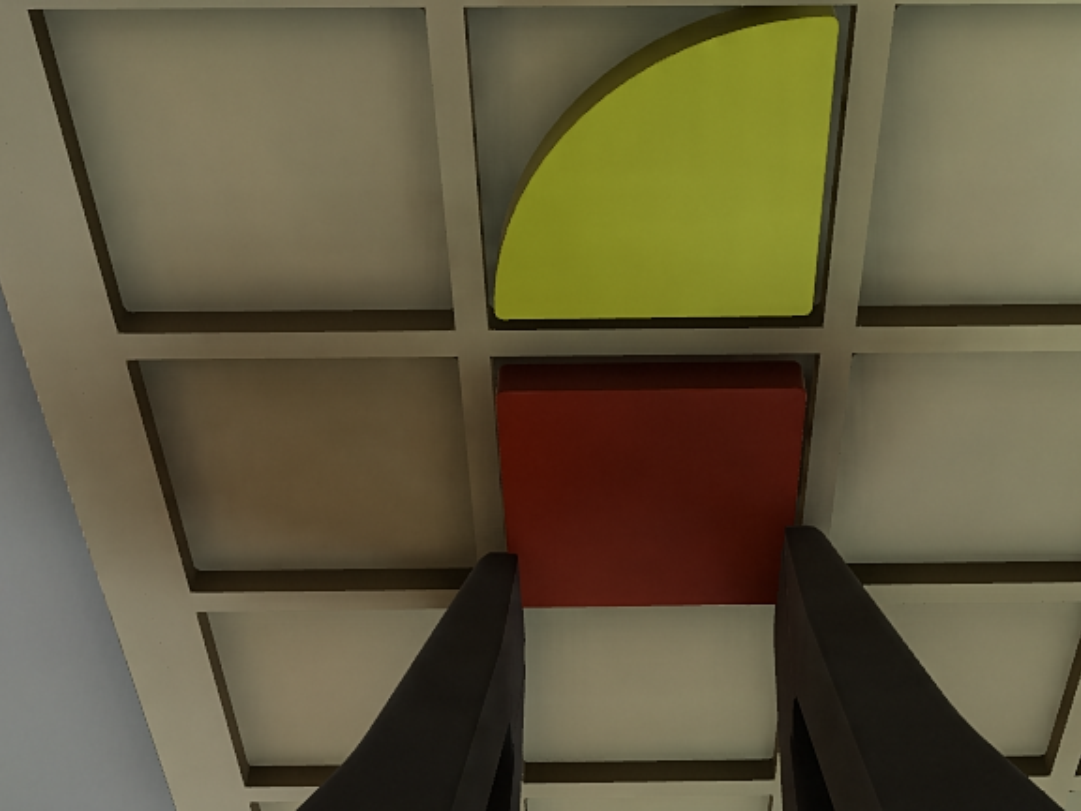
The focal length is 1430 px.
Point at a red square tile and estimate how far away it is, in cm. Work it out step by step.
Position in the image: (629, 519)
Edge pixels: (503, 486), (797, 482)
Size in pixels = √((797 - 503)² + (486 - 482)²) = 294 px
Actual size ≈ 2.5 cm
Depth = focal length × actual size / size in pixels = 1430 × 2.5 / 294 = 12.2 cm
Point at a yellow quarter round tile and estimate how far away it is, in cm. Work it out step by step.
Position in the image: (714, 137)
Edge pixels: (527, 162), (825, 162)
Size in pixels = 825 - 527 = 298 px
Actual size ≈ 2.2 cm
Depth = focal length × actual size / size in pixels = 1430 × 2.2 / 298 = 10.6 cm
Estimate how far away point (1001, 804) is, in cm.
8.3
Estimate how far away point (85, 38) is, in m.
0.101
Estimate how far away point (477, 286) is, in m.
0.111
